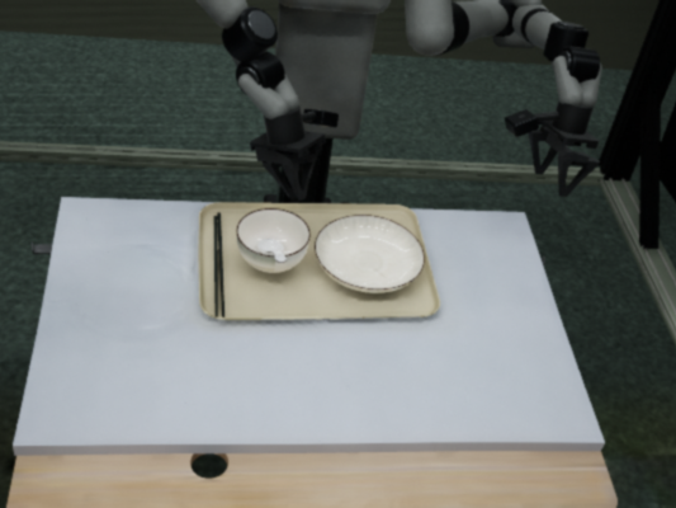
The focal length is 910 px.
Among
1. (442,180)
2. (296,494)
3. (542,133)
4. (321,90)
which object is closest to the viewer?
(296,494)

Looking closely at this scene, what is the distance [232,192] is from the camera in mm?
2563

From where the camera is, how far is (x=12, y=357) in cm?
206.2

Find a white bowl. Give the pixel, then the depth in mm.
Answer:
[298, 234], 1491 mm

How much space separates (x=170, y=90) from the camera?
2.89m

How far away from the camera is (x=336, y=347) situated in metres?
1.38

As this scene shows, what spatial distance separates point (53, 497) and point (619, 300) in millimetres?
1679

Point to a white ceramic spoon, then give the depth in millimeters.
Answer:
(268, 249), 1489 millimeters

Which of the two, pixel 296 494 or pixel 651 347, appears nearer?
pixel 296 494

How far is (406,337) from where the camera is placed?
140.6 cm

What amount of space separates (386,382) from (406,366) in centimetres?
4.7

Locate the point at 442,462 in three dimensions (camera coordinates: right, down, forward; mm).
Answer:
(145, 290, 1270)

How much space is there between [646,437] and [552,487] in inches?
36.62

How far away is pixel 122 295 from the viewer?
140.3 centimetres

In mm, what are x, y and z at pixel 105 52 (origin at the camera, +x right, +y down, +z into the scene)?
(-759, -658, 3009)

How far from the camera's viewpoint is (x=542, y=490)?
125.4 centimetres

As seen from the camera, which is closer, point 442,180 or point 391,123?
point 442,180

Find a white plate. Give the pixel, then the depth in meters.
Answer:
(359, 238), 1.546 meters

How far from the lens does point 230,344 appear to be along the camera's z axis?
1.35m

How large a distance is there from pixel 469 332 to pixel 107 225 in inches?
24.27
